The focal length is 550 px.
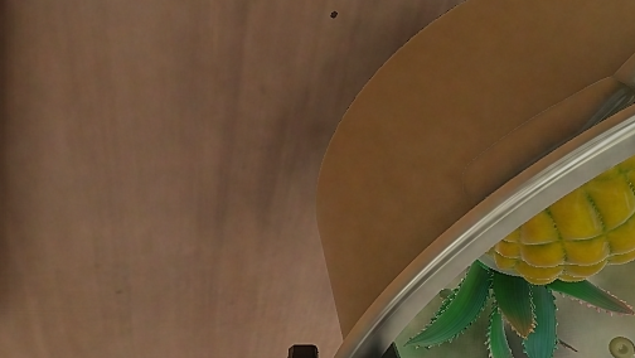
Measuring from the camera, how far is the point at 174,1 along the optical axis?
16.7 centimetres

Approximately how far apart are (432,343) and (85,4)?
155mm

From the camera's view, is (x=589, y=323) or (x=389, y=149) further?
(x=589, y=323)

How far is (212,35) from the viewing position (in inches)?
7.03

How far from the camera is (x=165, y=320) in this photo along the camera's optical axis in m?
0.280

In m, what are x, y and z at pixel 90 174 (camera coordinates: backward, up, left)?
(-0.203, 0.002, 0.085)

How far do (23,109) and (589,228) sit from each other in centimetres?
16.8

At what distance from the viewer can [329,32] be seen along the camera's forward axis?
0.190 m

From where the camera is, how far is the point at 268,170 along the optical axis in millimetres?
228

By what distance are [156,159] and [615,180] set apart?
0.508ft

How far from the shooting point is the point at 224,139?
0.210m

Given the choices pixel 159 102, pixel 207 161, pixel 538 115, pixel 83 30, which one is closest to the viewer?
pixel 538 115

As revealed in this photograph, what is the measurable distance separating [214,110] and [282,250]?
3.69 inches

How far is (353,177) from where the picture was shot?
13.1cm

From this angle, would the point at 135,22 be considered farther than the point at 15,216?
No

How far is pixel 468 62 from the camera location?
11.6cm

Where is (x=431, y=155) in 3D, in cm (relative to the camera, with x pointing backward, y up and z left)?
(-10.9, 0.5, -2.3)
